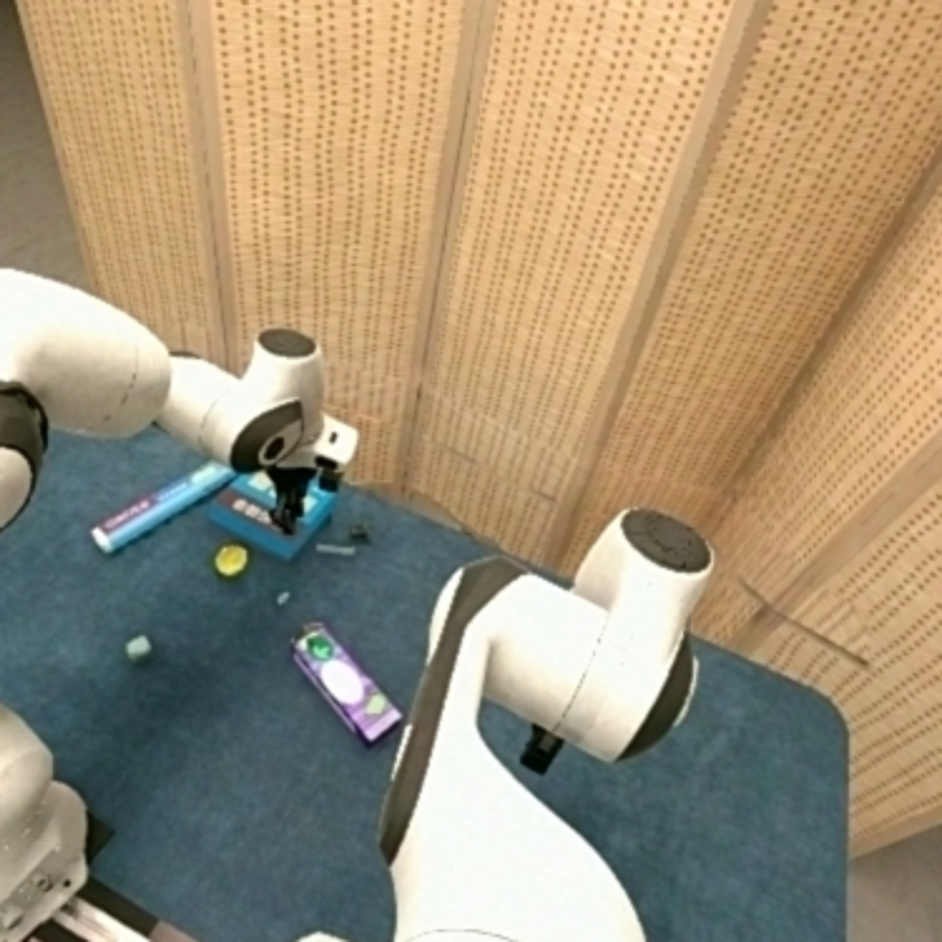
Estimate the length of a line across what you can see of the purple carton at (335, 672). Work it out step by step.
Real size: about 19.3 cm
Edges: (304, 634), (386, 735)
Size in pixels = sqrt((386 - 304)^2 + (735 - 634)^2) = 130 px
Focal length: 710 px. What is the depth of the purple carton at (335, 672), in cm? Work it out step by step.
Distance from the camera = focal length * real size / size in pixels = 710 * 19.3 / 130 = 105.4 cm
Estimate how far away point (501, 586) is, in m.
0.499
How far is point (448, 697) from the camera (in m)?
0.407
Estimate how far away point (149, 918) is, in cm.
122.8
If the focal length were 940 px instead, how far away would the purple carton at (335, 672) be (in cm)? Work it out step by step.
Distance from the camera = focal length * real size / size in pixels = 940 * 19.3 / 130 = 139.6 cm
